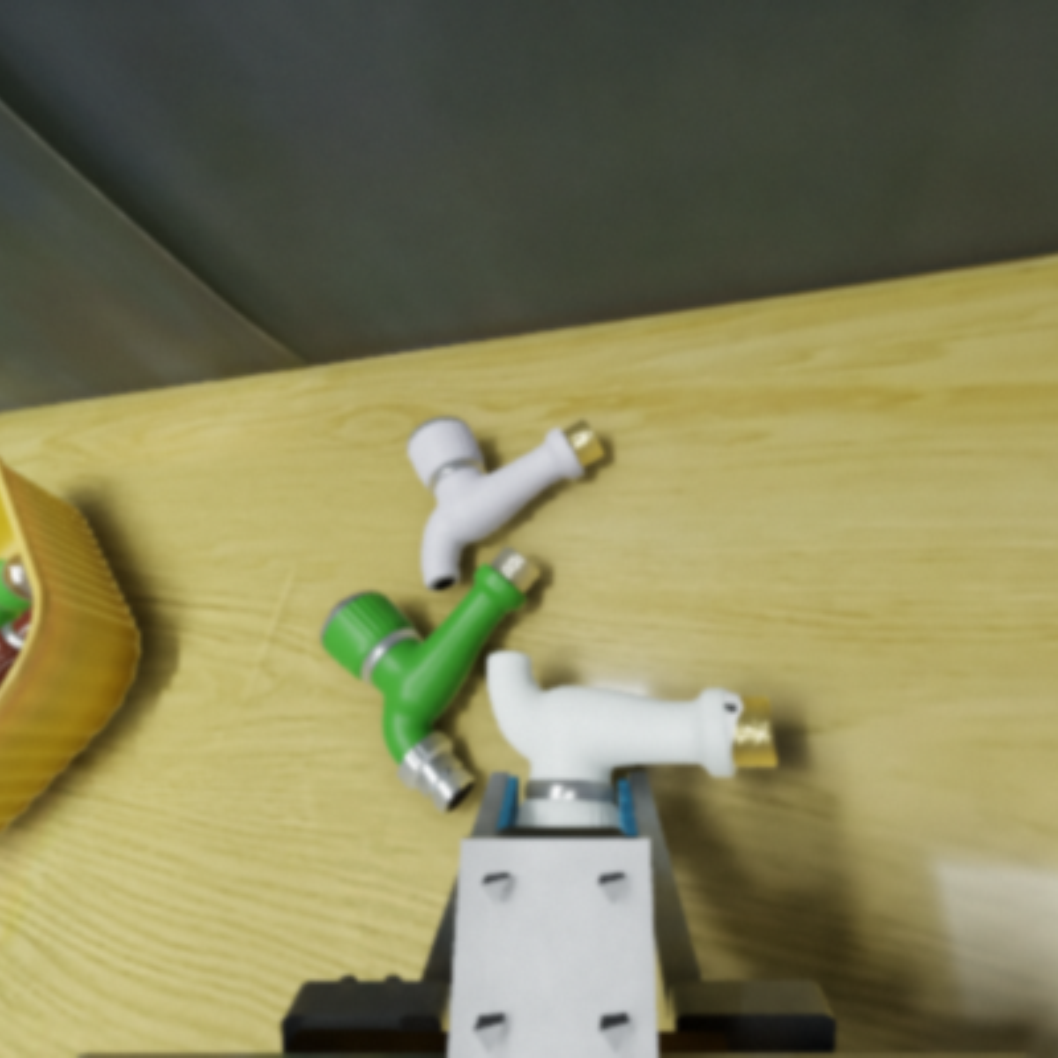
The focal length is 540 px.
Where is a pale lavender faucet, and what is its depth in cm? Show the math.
Position in the image: (477, 517)
Opposite edges: (431, 418), (515, 514)
Apparent size = sqrt((515 - 431)**2 + (514 - 418)**2) = 128 px
Actual size ~ 6.6 cm
Depth = focal length * actual size / apparent size = 540 * 6.6 / 128 = 27.8 cm
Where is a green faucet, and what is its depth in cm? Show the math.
Position in the image: (440, 665)
Opposite edges: (320, 631), (466, 677)
Apparent size = sqrt((466 - 320)**2 + (677 - 631)**2) = 153 px
Actual size ~ 6.8 cm
Depth = focal length * actual size / apparent size = 540 * 6.8 / 153 = 24.0 cm
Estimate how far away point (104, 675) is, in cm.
28.7
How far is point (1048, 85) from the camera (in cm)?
19.9
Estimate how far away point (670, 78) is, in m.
0.211
